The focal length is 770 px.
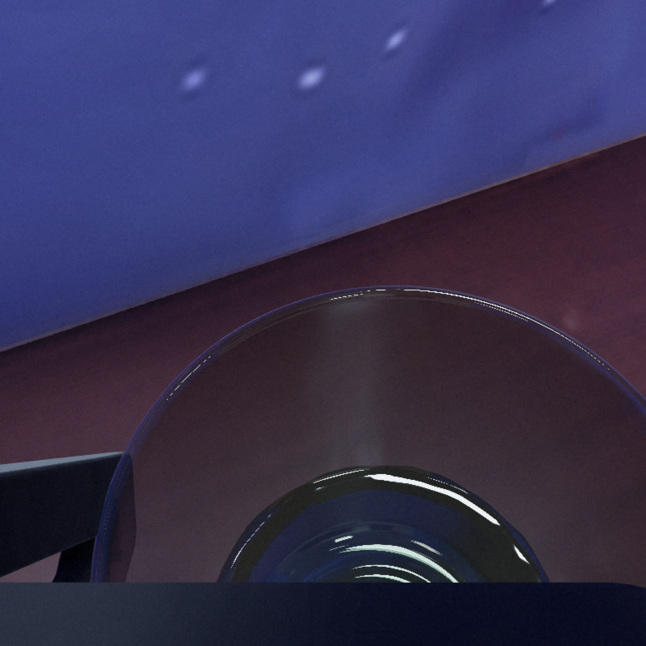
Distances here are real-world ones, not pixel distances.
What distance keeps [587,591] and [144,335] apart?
202mm

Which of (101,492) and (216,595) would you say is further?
(101,492)

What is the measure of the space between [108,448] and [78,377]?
0.025 meters

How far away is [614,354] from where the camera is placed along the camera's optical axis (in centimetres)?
21.9

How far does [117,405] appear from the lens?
212 mm

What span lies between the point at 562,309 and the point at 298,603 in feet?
0.684

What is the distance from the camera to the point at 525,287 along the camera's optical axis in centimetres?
23.3

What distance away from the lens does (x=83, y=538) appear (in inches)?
3.69

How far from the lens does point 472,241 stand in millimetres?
244

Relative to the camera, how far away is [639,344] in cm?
22.1

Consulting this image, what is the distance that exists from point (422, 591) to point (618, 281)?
21.9cm

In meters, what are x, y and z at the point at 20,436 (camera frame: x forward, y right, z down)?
(0.207, -0.080, 0.030)

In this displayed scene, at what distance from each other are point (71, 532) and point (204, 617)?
6.3cm

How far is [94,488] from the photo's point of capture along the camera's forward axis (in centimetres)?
9.7

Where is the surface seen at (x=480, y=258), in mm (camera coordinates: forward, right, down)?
(240, 50, -20)

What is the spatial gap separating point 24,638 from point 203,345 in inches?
7.54

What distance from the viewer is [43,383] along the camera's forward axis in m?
0.216

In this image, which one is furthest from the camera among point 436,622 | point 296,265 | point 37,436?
point 296,265

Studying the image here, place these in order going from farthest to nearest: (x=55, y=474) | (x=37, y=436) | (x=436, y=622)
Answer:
(x=37, y=436), (x=55, y=474), (x=436, y=622)

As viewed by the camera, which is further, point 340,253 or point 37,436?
point 340,253

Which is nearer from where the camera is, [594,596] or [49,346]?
[594,596]

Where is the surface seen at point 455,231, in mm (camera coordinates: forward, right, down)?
(246, 43, -30)

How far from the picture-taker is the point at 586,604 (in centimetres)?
3.3
